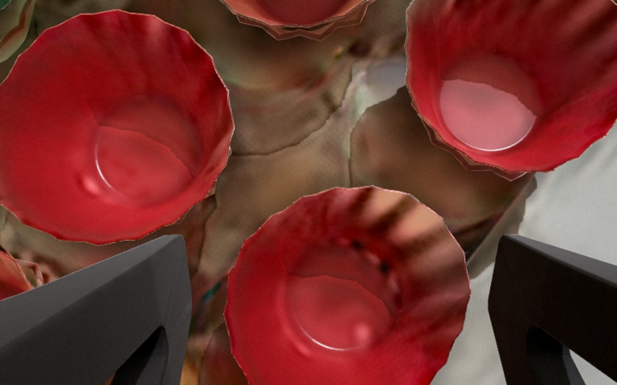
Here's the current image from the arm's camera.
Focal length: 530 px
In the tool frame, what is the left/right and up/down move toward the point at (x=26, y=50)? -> left 56 mm, up 29 mm
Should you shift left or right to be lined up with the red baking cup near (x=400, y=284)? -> right
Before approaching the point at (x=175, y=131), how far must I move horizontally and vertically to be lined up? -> left 34 mm, up 8 mm
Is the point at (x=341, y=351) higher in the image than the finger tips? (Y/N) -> N
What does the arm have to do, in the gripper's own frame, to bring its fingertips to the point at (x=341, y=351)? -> right 2 mm, down 30 mm, forward 13 mm
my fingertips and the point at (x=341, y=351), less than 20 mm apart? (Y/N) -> N
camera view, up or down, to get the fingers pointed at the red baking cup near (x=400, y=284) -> down
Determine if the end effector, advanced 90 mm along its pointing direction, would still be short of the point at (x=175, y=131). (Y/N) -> N
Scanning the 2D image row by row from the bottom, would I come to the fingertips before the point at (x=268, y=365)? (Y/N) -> N
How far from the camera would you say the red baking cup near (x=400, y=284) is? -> 112 mm
